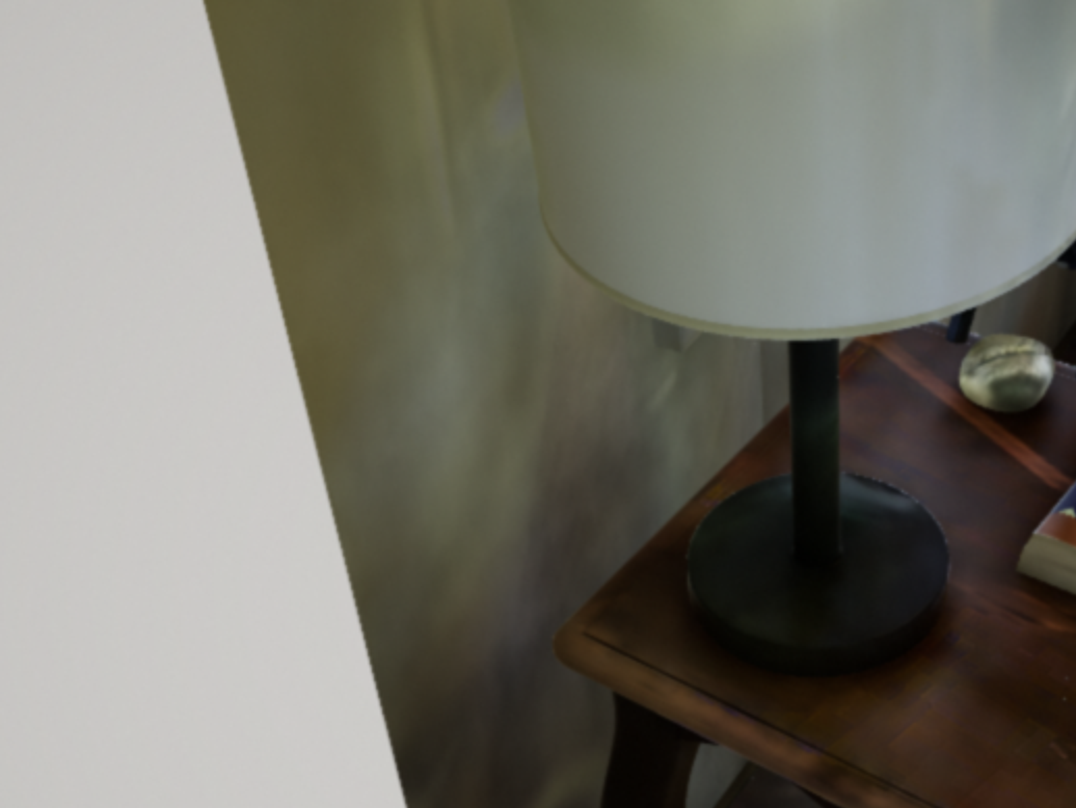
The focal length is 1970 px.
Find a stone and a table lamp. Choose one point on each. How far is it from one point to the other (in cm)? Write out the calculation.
Stone: pixel (993, 376), depth ≈ 119.9 cm
Table lamp: pixel (669, 175), depth ≈ 80.7 cm
Difference across the image ≈ 22.4 cm
Depth difference = 119.9 − 80.7 = 39.2 cm
Straight-line distance = √(difference across the image² + depth difference²) = √(22.4² + 39.2²) = 45.1 cm
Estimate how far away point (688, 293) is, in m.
0.85
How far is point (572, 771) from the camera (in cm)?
140.2
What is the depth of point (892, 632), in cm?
105.8
